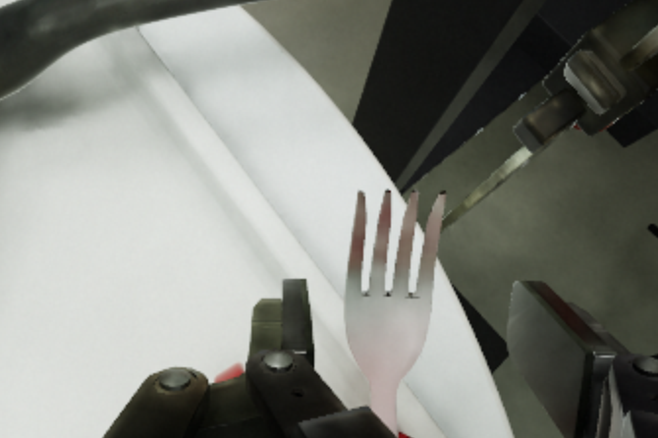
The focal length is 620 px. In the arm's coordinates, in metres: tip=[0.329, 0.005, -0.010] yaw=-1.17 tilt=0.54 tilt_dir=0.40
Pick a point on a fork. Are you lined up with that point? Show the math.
Fork: at (401, 330)
Going straight down, the gripper lands at: (396, 311)
Error right in the image: about 0.002 m
Error up in the image: about -0.005 m
Image right, in the arm's axes = (cos(yaw), sin(yaw)) = (cos(-1.17), sin(-1.17)) = (0.390, -0.921)
Image up, in the arm's axes = (-sin(yaw), cos(yaw)) = (0.921, 0.390)
Move = error right * image right + error up * image up = 0.002 * (0.390, -0.921) + (-0.005) * (0.921, 0.390) = (-0.004, -0.004) m
Goal = tip + move = (0.329, 0.005) + (-0.004, -0.004) = (0.325, 0.001) m
Length of the move = sqrt((-0.004)^2 + (-0.004)^2) = 0.006 m
Lined up (within 0.02 m)? 0.006 < 0.02, so yes
